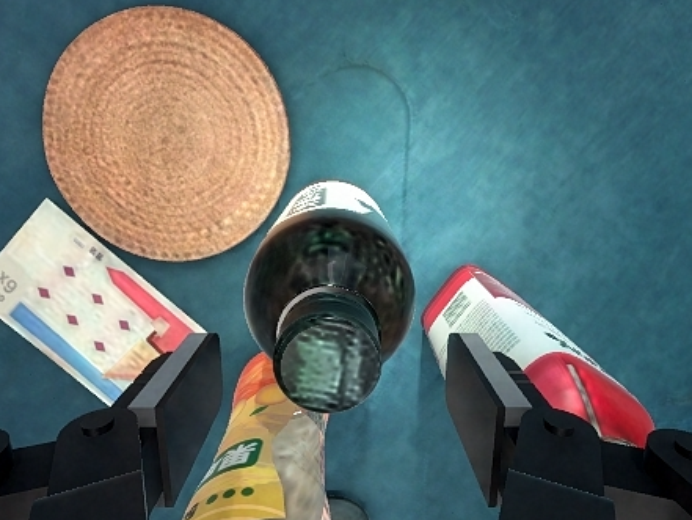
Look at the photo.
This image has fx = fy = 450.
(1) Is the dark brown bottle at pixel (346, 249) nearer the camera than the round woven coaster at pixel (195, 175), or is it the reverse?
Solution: The dark brown bottle.
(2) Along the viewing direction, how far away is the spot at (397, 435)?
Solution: Approximately 34.7 cm.
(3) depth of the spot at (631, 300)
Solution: Approximately 32.3 cm.
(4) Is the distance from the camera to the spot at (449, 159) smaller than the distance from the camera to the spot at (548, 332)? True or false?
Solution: False.
